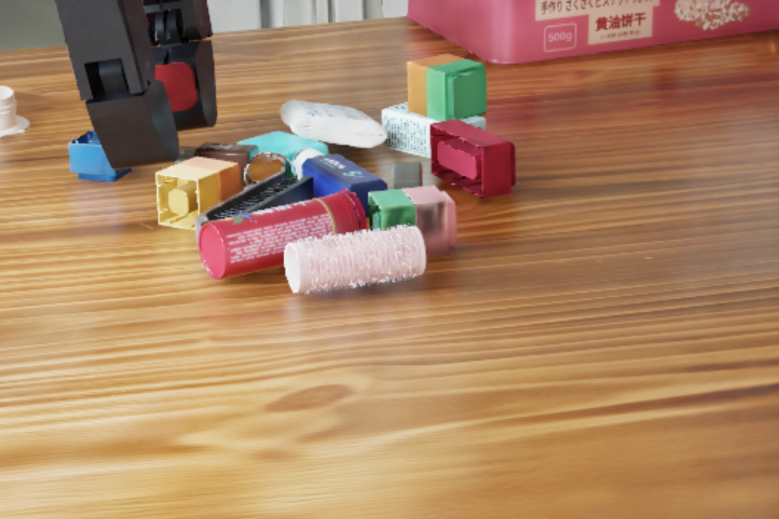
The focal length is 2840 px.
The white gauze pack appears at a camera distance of 6 feet.
